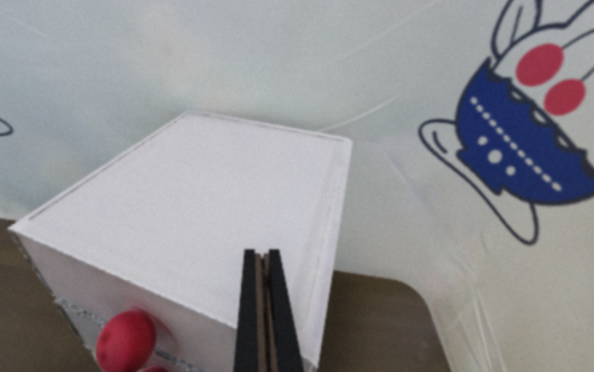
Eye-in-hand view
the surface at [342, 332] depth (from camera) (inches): 14
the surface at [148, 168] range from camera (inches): 8
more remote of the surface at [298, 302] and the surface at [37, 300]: surface at [37, 300]
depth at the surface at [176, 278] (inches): 5
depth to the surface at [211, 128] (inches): 10
